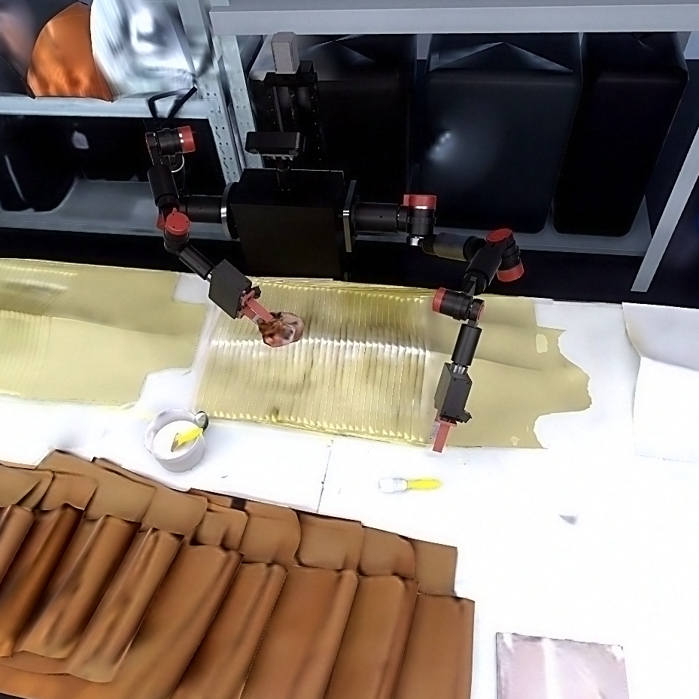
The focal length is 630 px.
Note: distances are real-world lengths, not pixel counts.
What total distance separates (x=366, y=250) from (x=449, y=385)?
5.904 feet

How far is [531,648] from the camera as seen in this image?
125.8 centimetres

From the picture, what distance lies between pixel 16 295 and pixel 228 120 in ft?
3.414

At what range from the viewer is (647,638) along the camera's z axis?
1.268 meters

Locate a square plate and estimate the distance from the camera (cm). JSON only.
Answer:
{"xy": [587, 679], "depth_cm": 122.1}

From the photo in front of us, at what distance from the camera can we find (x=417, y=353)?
1.632 meters

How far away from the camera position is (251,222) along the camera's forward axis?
1784mm

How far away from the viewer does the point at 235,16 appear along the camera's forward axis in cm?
206.2

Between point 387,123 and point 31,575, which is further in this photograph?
point 387,123

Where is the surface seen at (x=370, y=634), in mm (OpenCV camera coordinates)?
(41, 568, 1261)

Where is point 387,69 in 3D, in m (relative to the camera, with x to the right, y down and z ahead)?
(0.134, -1.006, 2.289)

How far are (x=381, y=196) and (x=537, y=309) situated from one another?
3.593ft

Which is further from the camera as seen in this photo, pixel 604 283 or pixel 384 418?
pixel 604 283

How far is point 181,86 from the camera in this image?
2.334 metres

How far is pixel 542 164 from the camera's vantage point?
2473 millimetres

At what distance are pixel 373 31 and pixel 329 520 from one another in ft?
5.019

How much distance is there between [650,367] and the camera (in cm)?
157.9

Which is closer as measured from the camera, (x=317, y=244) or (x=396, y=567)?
(x=396, y=567)
